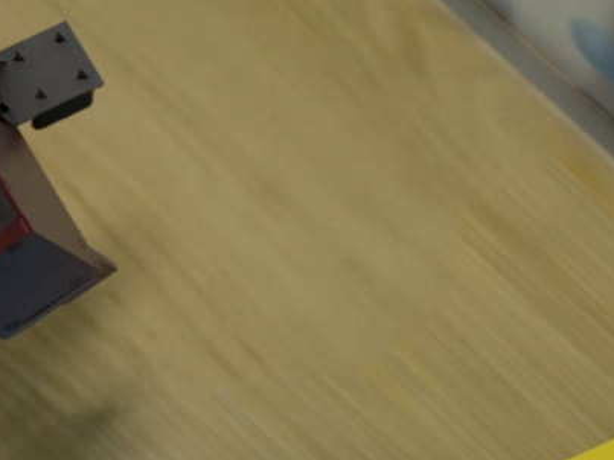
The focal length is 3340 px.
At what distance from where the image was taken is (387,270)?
135.7 centimetres

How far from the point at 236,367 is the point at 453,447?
9.2cm

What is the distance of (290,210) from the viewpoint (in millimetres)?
1362

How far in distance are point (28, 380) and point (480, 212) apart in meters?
0.197

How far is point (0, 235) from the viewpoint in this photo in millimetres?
1055

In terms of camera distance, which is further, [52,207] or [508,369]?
[508,369]

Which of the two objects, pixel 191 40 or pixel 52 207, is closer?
pixel 52 207

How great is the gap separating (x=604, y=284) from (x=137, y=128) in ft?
0.659

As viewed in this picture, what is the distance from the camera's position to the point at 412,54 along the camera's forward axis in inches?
54.55

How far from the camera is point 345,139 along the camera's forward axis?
1372 mm

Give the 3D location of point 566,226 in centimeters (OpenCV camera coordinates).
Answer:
(10.6, -0.2, 136.7)

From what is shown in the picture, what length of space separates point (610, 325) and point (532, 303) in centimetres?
3.3

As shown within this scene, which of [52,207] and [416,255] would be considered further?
[416,255]

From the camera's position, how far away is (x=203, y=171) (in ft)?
4.478

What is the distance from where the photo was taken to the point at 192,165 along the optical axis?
136.5 centimetres

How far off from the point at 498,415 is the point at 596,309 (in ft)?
0.198

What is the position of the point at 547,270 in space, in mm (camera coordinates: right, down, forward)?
(98, 16, 1360)

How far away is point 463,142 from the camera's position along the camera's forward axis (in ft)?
4.511

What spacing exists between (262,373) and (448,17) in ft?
0.567

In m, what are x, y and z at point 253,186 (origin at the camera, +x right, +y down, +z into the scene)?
(-0.022, -0.018, 1.364)

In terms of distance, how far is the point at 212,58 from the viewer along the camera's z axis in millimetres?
1380
